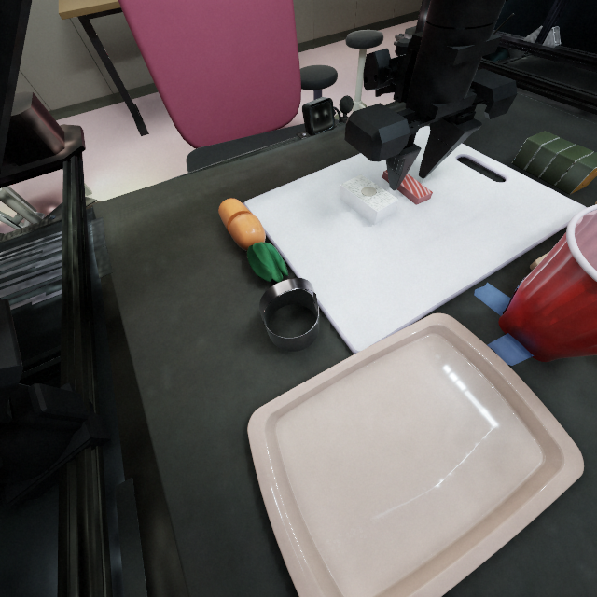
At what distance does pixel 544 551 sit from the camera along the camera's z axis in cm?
16.5

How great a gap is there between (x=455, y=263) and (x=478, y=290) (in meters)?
0.04

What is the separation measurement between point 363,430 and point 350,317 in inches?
4.04

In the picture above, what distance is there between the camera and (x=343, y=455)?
0.20m

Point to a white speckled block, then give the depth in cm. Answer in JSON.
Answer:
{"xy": [369, 194], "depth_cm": 32.2}

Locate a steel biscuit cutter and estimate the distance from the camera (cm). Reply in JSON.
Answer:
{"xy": [278, 300], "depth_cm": 26.4}

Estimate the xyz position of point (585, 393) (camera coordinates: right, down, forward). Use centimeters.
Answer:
(24.3, 8.0, 21.2)

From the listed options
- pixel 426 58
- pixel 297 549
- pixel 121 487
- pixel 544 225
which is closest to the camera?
pixel 297 549

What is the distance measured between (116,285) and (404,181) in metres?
0.41

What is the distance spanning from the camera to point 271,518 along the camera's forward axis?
17.4 cm

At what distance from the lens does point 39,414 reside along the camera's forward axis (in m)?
0.17

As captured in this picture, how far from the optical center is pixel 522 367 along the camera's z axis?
226 mm

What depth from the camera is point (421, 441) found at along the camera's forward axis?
0.20 m

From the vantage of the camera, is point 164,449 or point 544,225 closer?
point 164,449

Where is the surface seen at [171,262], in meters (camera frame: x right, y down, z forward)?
(-0.166, -0.047, 0.326)

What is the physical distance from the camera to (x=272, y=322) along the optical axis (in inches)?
10.61

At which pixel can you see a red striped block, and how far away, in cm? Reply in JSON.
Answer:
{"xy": [412, 189], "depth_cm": 34.0}

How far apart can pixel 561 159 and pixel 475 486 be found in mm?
412

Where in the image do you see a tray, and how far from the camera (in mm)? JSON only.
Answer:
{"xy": [344, 491], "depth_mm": 187}

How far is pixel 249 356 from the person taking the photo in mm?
251

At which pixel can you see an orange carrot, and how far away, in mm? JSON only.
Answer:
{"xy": [255, 242], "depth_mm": 301}

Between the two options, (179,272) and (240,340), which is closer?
(240,340)
